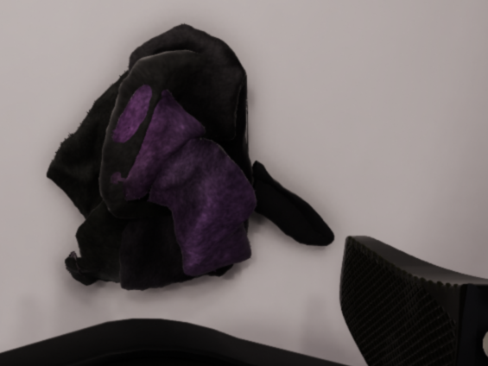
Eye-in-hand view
Along the approach axis, how far is pixel [432, 114] ahead of the jaws (cm)? Just the number.
7.2
Which is the closer one to the gripper tips, pixel [218, 198] or pixel [41, 325]?
pixel [218, 198]
To get my fingers lined up with pixel [432, 114], which way and how far do I move sideways (cm)?
right 10.4
How far is pixel [432, 114] displaced vertically from the end effector's aim, in the end effector frame (cm)?
up 3.0
